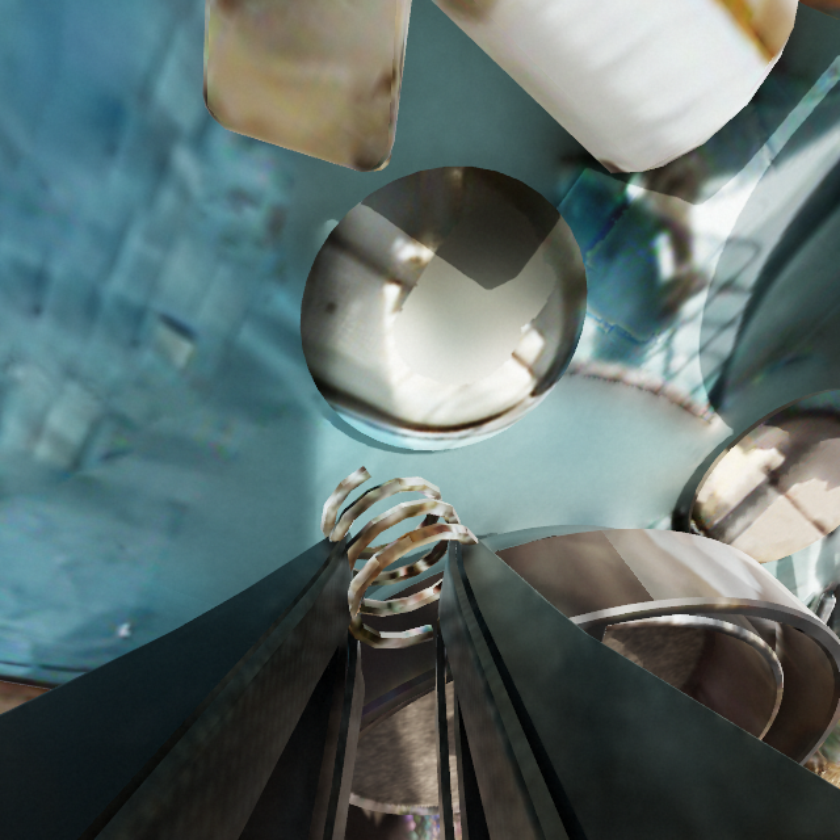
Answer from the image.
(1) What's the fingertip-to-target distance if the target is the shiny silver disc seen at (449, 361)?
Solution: 59 millimeters.
